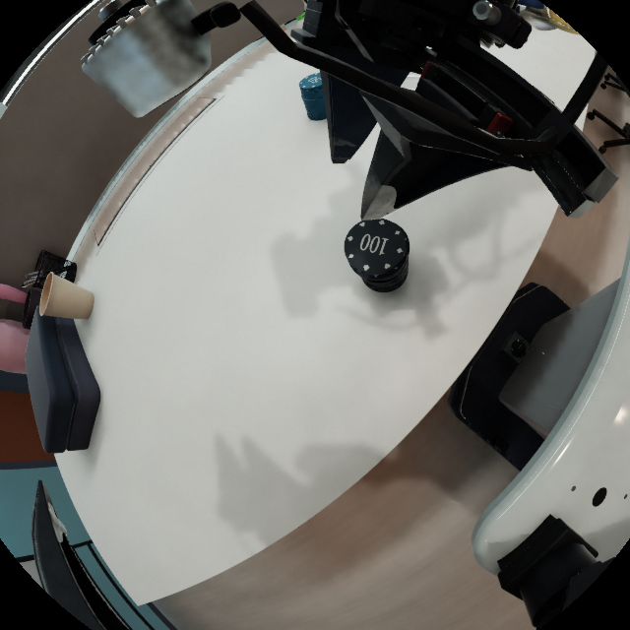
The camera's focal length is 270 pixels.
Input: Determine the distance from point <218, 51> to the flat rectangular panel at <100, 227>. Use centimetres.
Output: 47.7 cm or so.
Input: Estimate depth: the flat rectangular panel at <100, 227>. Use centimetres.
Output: Roughly 41.0 cm from the viewpoint.
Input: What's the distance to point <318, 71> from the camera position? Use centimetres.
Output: Close to 29.7 cm.
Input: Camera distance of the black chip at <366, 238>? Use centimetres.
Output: Approximately 15.8 cm.
